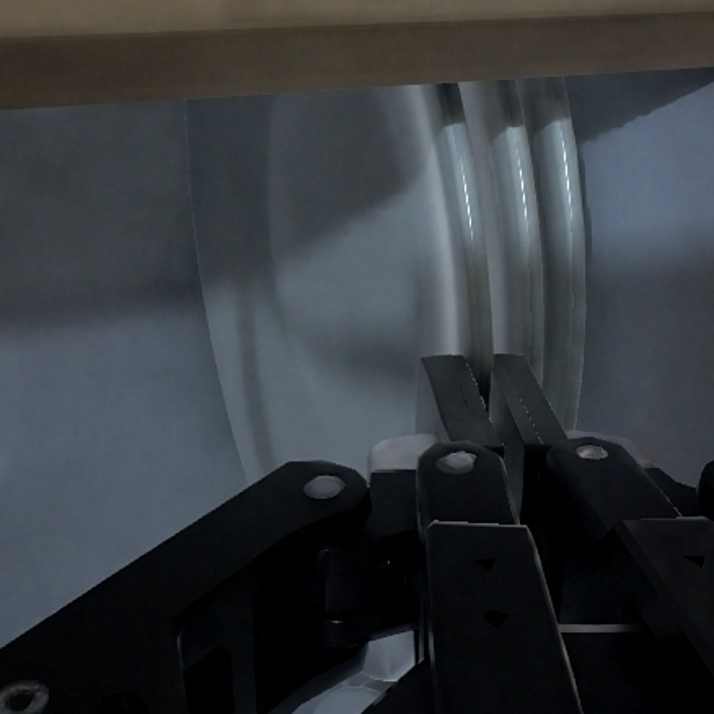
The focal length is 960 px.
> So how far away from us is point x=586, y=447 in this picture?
roughly 13.2 centimeters
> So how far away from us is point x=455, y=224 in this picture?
roughly 16.3 centimeters
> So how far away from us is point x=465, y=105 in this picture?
roughly 19.5 centimeters
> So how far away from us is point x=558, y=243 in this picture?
roughly 17.5 centimeters
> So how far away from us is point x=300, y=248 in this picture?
roughly 29.1 centimeters
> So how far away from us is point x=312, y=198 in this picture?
roughly 27.4 centimeters
